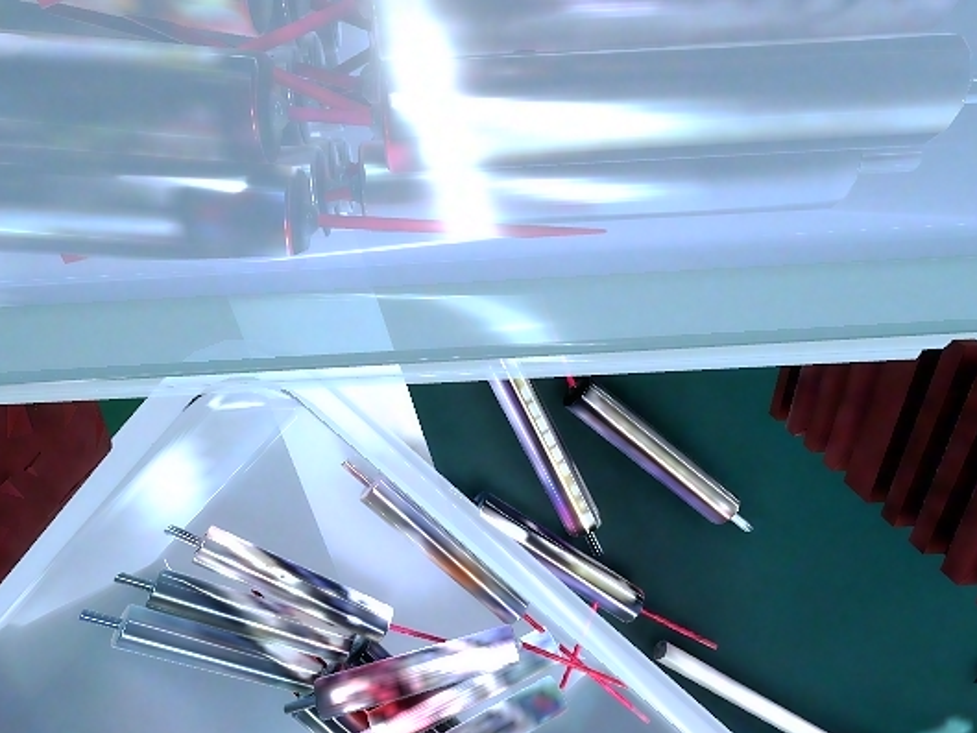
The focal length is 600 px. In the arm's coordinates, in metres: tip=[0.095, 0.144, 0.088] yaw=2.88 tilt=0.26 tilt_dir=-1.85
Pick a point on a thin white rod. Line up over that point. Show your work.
Thin white rod: at (682, 661)
Where the gripper would land: (427, 308)
Gap right in the image: about 0.074 m
Gap up in the image: about -0.116 m
Image right, in the arm's axes = (cos(yaw), sin(yaw)) = (cos(2.88), sin(2.88)) = (-0.966, 0.259)
Image up, in the arm's axes = (-sin(yaw), cos(yaw)) = (-0.259, -0.966)
Move = gap right * image right + gap up * image up = 0.074 * (-0.966, 0.259) + (-0.116) * (-0.259, -0.966) = (-0.041, 0.131) m
Goal = tip + move = (0.095, 0.144) + (-0.041, 0.131) = (0.054, 0.275) m
Distance to move = sqrt((-0.041)^2 + 0.131^2) = 0.137 m
Already lined up (within 0.02 m)? 0.137 >= 0.02, so no
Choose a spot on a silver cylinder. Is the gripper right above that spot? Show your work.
Silver cylinder: at (144, 626)
Where the gripper would land: (427, 308)
Gap right in the image: about -0.080 m
Gap up in the image: about -0.077 m
Image right, in the arm's axes = (cos(yaw), sin(yaw)) = (cos(2.88), sin(2.88)) = (-0.966, 0.259)
Image up, in the arm's axes = (-sin(yaw), cos(yaw)) = (-0.259, -0.966)
Move = gap right * image right + gap up * image up = -0.080 * (-0.966, 0.259) + (-0.077) * (-0.259, -0.966) = (0.097, 0.054) m
Goal = tip + move = (0.095, 0.144) + (0.097, 0.054) = (0.192, 0.198) m
Distance to move = sqrt(0.097^2 + 0.054^2) = 0.111 m
Lined up (within 0.02 m)? 0.111 >= 0.02, so no
